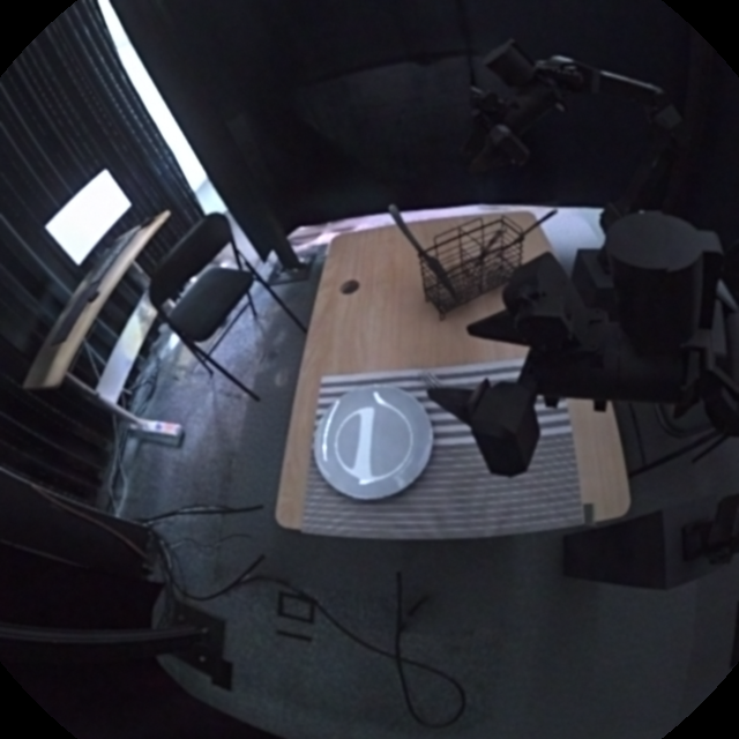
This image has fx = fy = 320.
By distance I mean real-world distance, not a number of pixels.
(1) Quick check: how far is the spot at (400, 601) from the spot at (209, 636)? Reply in plain English.
Solution: About 80 cm, straight-line.
(2) Check the photo: how much farther is the spot at (251, 582) than the white round plate located at (352, 446)? Reply in plain English.
Solution: 45 cm farther.
(3) Estimate the distance that separates the spot at (251, 582) and the white round plate located at (352, 446). Reply in plain English.
Solution: Close to 91 cm.
(4) Let me know the depth of the spot at (479, 371). Reply in plain English.
Solution: Roughly 56 cm.
